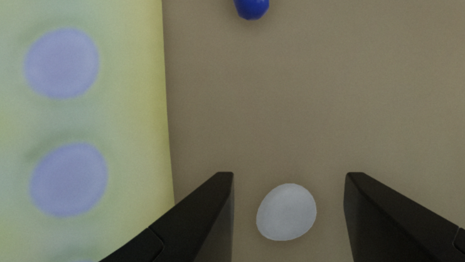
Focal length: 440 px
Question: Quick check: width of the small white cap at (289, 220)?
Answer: approx. 1.5 cm

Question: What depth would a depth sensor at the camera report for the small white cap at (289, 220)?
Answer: approx. 11.4 cm

